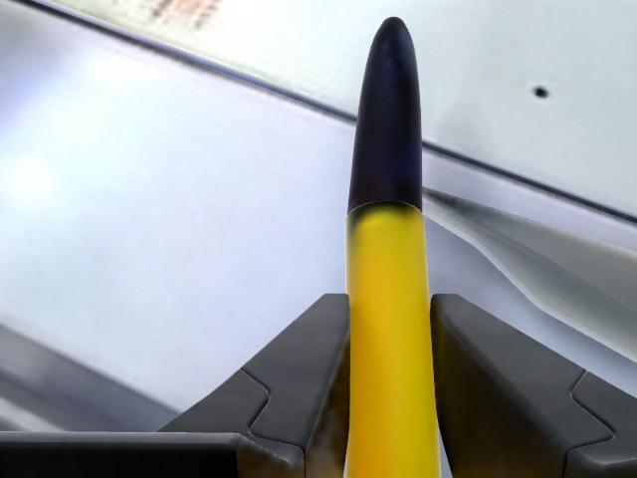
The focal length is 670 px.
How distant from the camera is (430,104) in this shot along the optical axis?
16.5 centimetres

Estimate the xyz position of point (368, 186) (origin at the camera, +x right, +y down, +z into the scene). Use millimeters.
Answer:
(9, -9, 118)

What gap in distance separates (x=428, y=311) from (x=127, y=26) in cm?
11.9

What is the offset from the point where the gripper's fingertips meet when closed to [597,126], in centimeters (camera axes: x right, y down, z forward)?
(5.6, -4.1, 5.0)

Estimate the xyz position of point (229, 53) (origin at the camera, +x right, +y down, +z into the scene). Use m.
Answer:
(-0.023, -0.048, 0.174)

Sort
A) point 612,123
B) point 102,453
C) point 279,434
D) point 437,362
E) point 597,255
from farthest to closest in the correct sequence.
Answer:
point 612,123, point 597,255, point 437,362, point 279,434, point 102,453

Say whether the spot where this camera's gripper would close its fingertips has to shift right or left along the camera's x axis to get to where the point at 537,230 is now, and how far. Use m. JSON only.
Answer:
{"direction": "right", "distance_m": 0.034}

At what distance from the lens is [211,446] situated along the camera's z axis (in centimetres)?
3.6

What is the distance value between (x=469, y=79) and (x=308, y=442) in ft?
0.421

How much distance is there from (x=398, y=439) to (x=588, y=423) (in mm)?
38

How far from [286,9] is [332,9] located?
0.013 metres

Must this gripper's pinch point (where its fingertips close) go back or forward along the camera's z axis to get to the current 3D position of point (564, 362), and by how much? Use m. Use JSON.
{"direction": "back", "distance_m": 0.034}

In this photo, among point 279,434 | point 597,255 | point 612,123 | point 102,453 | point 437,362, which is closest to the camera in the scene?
point 102,453

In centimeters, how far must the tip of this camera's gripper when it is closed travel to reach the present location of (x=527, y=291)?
3.7

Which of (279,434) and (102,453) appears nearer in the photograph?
(102,453)

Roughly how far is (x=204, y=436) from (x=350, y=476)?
0.219 ft

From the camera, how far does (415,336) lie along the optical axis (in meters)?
0.105

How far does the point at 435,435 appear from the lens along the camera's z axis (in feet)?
0.328

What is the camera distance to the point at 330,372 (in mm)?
76

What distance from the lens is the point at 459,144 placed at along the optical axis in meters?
0.160

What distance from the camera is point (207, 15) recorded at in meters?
0.181

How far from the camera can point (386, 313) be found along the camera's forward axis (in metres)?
0.105

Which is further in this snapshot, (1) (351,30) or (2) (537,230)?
(1) (351,30)

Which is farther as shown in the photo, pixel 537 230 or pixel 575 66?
pixel 575 66

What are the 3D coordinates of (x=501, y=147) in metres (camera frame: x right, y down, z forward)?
(0.043, -0.022, 0.159)

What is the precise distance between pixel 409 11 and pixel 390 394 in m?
0.116

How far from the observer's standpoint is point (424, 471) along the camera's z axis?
0.314 ft
